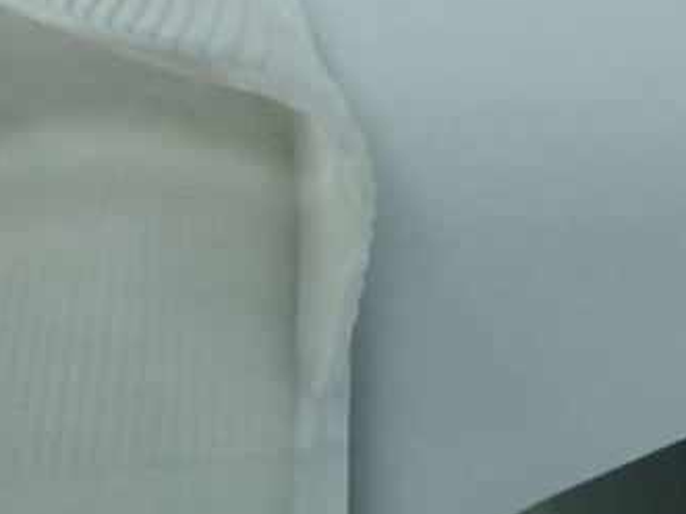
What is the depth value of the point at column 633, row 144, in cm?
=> 22.3 cm
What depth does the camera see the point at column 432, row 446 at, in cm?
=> 16.2 cm
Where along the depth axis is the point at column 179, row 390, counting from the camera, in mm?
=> 153 mm
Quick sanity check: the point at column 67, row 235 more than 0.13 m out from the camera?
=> yes
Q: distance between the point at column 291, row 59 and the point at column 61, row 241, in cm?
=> 5.4 cm
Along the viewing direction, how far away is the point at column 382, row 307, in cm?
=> 18.1 cm
